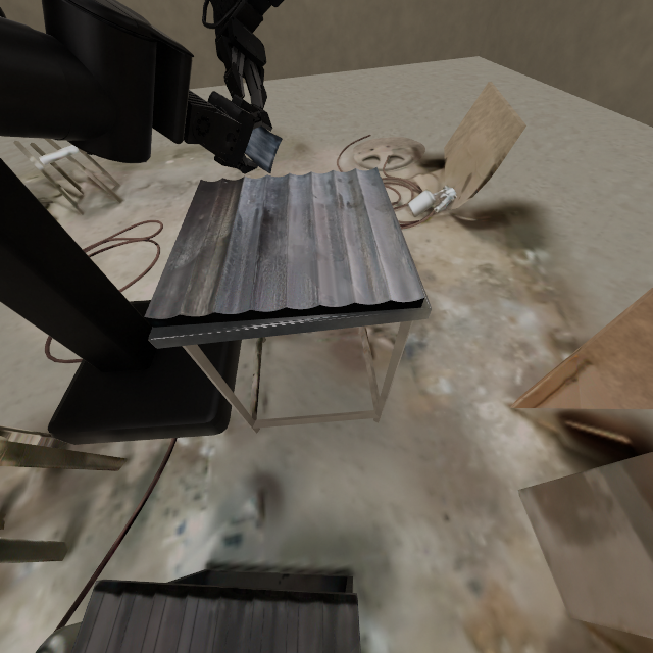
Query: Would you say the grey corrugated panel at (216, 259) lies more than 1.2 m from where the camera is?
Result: no
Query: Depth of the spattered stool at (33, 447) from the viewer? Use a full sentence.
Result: From where the picture was taken, the spattered stool at (33, 447) is about 0.769 m away.
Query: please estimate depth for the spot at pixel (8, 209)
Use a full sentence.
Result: The spot at pixel (8, 209) lies at roughly 0.588 m from the camera.
